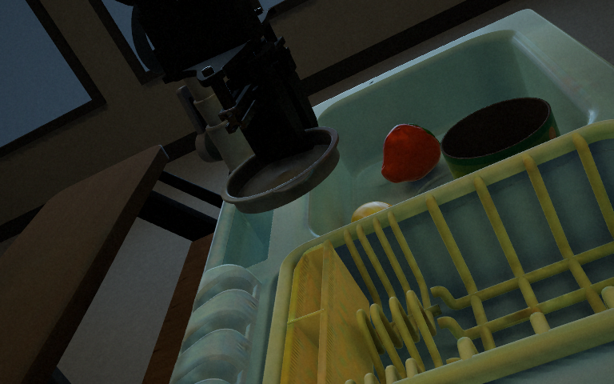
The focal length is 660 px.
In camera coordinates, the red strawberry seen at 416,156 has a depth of 0.466 m.
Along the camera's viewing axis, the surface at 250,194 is 0.333 m out.
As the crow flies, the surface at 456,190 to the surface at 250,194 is 0.101 m.
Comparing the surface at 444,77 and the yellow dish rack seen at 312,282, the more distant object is the surface at 444,77.
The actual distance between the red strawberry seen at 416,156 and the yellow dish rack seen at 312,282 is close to 0.173 m.
